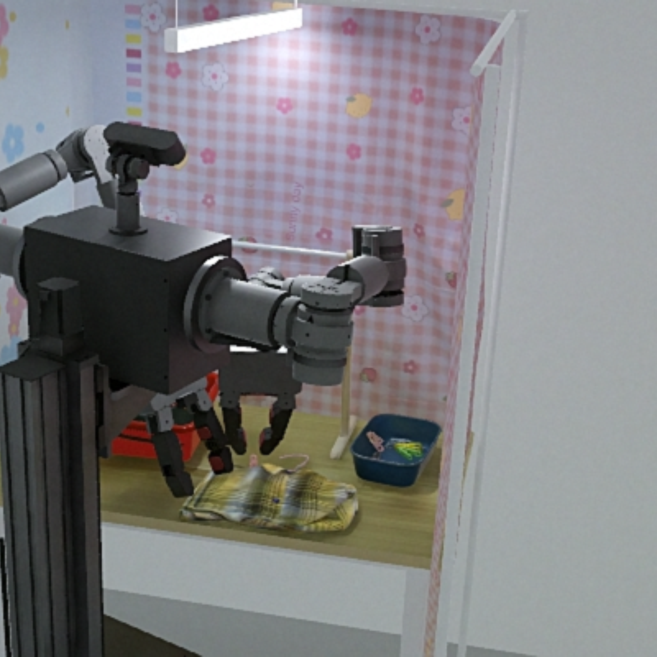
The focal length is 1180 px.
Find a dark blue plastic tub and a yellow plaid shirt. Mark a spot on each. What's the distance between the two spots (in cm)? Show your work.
Dark blue plastic tub: at (422, 429), depth ≈ 276.9 cm
Yellow plaid shirt: at (270, 506), depth ≈ 243.6 cm
Gap in the image plane ≈ 36.2 cm
Depth gap = 276.9 - 243.6 = 33.3 cm
Straight-line distance = sqrt(gap in the image plane^2 + depth gap^2) = sqrt(36.2^2 + 33.3^2) = 49.2 cm
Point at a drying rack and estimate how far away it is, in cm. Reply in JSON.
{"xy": [345, 411], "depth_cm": 276.4}
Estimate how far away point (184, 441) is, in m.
2.610
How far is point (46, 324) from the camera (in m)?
1.939
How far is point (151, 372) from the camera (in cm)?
200.5
